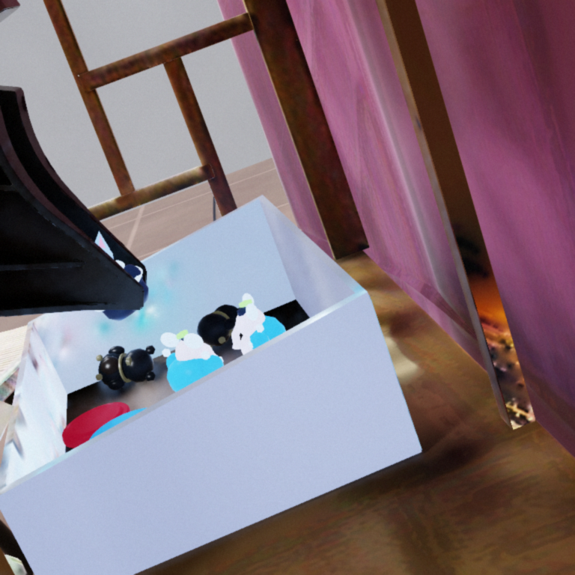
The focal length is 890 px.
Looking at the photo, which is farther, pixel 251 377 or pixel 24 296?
pixel 24 296

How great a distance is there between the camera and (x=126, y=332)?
2.096 feet

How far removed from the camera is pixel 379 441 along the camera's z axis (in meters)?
0.405

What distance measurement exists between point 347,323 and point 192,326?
0.278m

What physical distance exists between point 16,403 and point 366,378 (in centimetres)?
20.0

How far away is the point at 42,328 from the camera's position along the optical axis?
625 mm

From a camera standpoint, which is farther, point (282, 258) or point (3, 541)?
point (3, 541)

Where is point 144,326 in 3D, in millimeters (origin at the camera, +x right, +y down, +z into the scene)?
(-103, 28, 641)

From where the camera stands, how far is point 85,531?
0.389m

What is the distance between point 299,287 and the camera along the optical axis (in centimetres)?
60.3

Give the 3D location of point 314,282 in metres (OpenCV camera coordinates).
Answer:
(0.015, -0.003, 0.517)

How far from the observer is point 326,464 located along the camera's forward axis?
0.403 metres

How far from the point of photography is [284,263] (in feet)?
2.091

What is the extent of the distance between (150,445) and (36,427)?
136mm

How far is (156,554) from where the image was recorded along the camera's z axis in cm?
39.8

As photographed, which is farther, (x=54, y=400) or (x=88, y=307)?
(x=54, y=400)

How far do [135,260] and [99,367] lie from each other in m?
0.164
